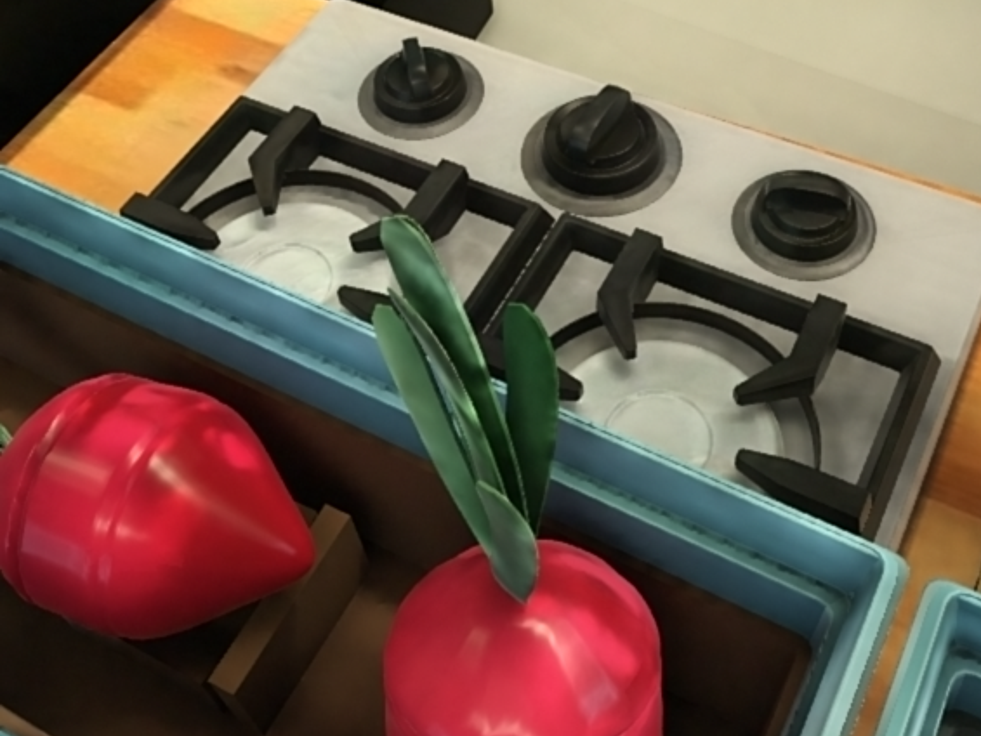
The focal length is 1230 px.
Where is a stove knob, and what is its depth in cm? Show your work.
Pixel: (421, 70)
Edge pixels: (379, 65), (459, 105)
Size in the image = √((459 − 379)² + (105 − 65)²) = 89 px
Real size ≈ 3.7 cm
Distance = focal length × real size / size in the image = 1230 × 3.7 / 89 = 51.1 cm
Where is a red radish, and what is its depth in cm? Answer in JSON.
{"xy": [582, 651], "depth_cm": 19.4}
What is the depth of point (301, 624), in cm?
24.7
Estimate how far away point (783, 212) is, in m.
0.429
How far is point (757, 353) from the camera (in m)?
0.407
